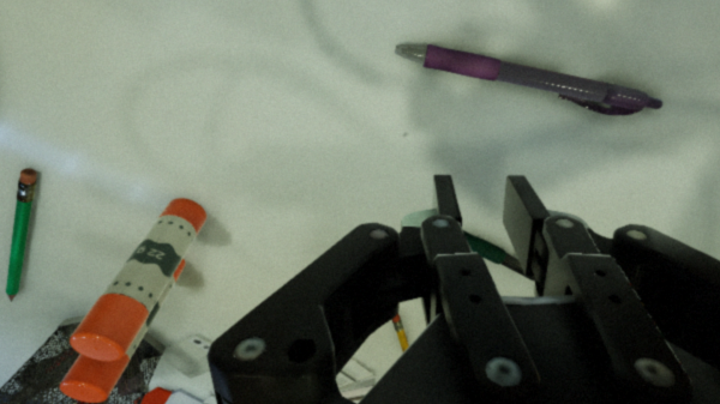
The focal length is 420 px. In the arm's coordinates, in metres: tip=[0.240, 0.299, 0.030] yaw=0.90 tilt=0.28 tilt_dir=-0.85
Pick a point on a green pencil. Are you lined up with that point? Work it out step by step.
Green pencil: pixel (21, 237)
Where the gripper would land: (464, 102)
Gap right in the picture ≈ -0.316 m
Gap up in the picture ≈ -0.119 m
Picture right, in the arm's axes = (cos(yaw), sin(yaw)) = (cos(0.90), sin(0.90)) = (0.622, 0.783)
Picture up, in the arm's axes = (-sin(yaw), cos(yaw)) = (-0.783, 0.622)
Move = gap right * picture right + gap up * picture up = -0.316 * (0.622, 0.783) + (-0.119) * (-0.783, 0.622) = (-0.103, -0.321) m
New position = tip + move = (0.240, 0.299) + (-0.103, -0.321) = (0.137, -0.022) m
Distance to move = sqrt((-0.103)^2 + (-0.321)^2) = 0.337 m
Lined up (within 0.02 m)? 0.337 >= 0.02, so no
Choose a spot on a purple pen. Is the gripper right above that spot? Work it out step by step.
Purple pen: pixel (618, 96)
Where the gripper would land: (464, 102)
Gap right in the picture ≈ 0.077 m
Gap up in the picture ≈ 0.013 m
Picture right, in the arm's axes = (cos(yaw), sin(yaw)) = (cos(0.90), sin(0.90)) = (0.622, 0.783)
Picture up, in the arm's axes = (-sin(yaw), cos(yaw)) = (-0.783, 0.622)
Move = gap right * picture right + gap up * picture up = 0.077 * (0.622, 0.783) + 0.013 * (-0.783, 0.622) = (0.038, 0.068) m
New position = tip + move = (0.240, 0.299) + (0.038, 0.068) = (0.278, 0.367) m
Distance to move = sqrt(0.038^2 + 0.068^2) = 0.078 m
Lined up (within 0.02 m)? 0.078 >= 0.02, so no
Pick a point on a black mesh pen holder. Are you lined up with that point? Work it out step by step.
Black mesh pen holder: pixel (150, 348)
Where the gripper would land: (464, 102)
Gap right in the picture ≈ -0.280 m
Gap up in the picture ≈ -0.279 m
Picture right, in the arm's axes = (cos(yaw), sin(yaw)) = (cos(0.90), sin(0.90)) = (0.622, 0.783)
Picture up, in the arm's axes = (-sin(yaw), cos(yaw)) = (-0.783, 0.622)
Move = gap right * picture right + gap up * picture up = -0.280 * (0.622, 0.783) + (-0.279) * (-0.783, 0.622) = (0.044, -0.393) m
New position = tip + move = (0.240, 0.299) + (0.044, -0.393) = (0.284, -0.094) m
Distance to move = sqrt(0.044^2 + (-0.393)^2) = 0.395 m
Lined up (within 0.02 m)? 0.395 >= 0.02, so no
